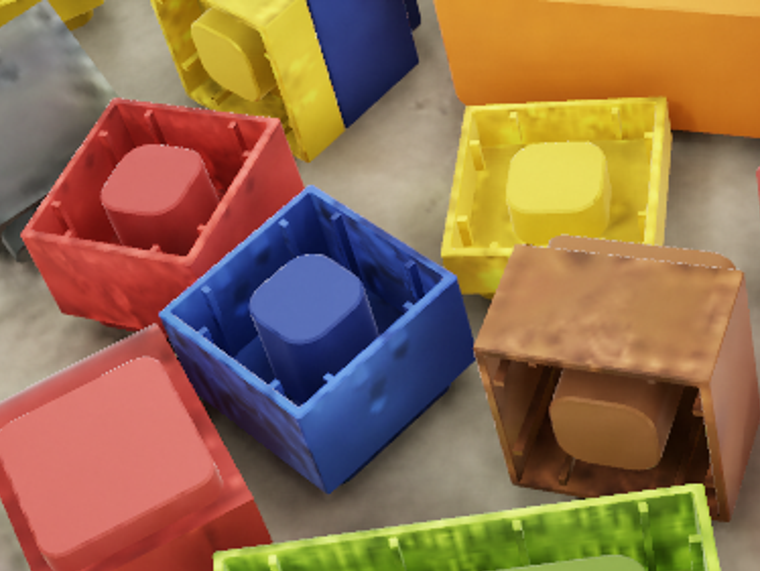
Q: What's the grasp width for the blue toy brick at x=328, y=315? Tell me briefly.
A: Maybe 3.8 cm.
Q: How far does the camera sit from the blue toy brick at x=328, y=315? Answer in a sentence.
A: Its depth is about 28.3 cm.
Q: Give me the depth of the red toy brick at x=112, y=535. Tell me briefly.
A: Around 26.8 cm.
